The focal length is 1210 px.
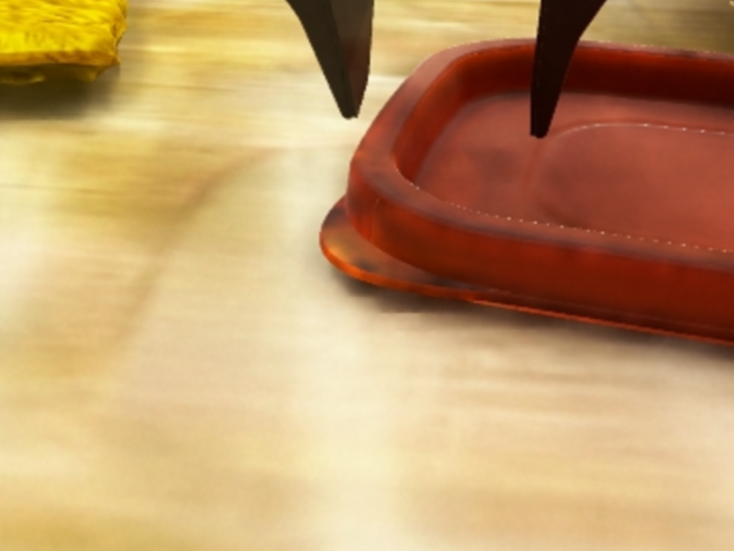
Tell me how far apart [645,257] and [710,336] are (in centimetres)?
1.5

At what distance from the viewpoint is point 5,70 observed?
0.857ft

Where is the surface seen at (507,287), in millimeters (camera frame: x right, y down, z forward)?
(21, 2, 183)

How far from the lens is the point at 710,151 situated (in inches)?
9.57

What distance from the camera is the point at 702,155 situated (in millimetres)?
241

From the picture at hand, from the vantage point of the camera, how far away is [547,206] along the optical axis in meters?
0.216

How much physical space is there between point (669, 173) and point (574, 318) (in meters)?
0.061

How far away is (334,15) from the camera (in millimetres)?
215

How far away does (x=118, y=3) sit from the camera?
0.298 meters

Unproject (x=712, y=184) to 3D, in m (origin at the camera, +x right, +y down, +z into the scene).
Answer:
(0.064, -0.017, 0.227)

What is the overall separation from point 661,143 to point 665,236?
4.7 centimetres

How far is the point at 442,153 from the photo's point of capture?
9.36 inches

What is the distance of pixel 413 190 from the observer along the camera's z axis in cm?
19.5

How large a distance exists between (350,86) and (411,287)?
2.33 inches

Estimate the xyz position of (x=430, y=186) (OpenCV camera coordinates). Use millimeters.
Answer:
(12, -16, 223)

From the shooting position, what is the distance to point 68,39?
25.9cm

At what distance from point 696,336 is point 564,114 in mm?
93
